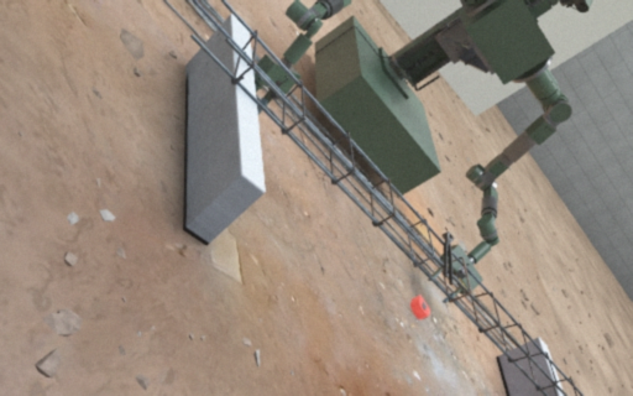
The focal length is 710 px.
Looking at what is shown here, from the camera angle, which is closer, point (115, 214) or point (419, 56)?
point (115, 214)

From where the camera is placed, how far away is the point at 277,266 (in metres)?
1.734

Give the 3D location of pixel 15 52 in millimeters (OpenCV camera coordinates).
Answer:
(-556, -268, 1311)

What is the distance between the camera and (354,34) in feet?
8.666

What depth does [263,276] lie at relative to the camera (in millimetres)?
1650

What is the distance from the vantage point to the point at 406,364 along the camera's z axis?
6.789 ft

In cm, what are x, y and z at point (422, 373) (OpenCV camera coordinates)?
(31.9, 52.8, 214.4)

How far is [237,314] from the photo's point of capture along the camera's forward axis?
1.472 meters

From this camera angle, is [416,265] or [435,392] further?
[435,392]

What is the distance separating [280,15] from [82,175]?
1.737 m

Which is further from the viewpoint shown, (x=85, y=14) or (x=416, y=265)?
(x=416, y=265)

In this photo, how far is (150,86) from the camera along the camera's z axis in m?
1.668

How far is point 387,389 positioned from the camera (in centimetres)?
187.8

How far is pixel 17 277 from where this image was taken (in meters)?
1.040

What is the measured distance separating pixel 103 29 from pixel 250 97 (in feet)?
1.231

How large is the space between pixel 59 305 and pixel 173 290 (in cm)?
28.2

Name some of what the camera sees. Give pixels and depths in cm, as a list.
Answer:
- grey rebar cage [229, 42]: 150.5 cm
- grey concrete block [219, 140]: 151.5 cm
- red tape measure [419, 309]: 233.3 cm

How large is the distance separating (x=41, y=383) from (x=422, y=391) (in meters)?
1.322
